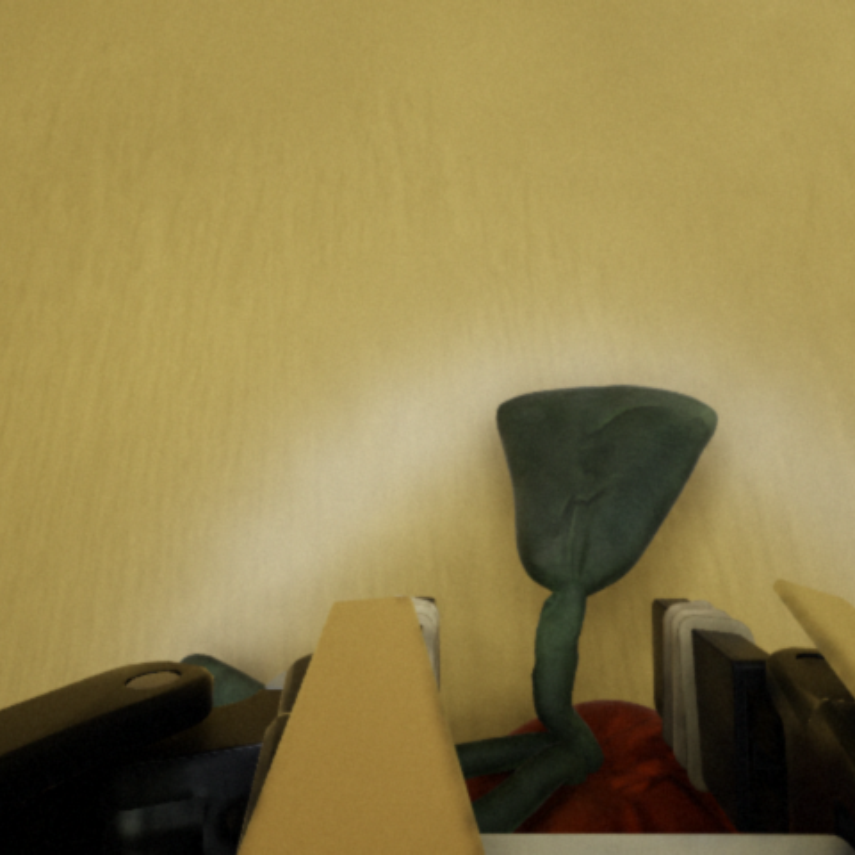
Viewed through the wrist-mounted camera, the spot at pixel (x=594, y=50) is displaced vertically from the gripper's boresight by 22.2 cm up.
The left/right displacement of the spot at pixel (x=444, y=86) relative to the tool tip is 3.2 cm to the left.
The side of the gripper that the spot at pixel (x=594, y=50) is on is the right.
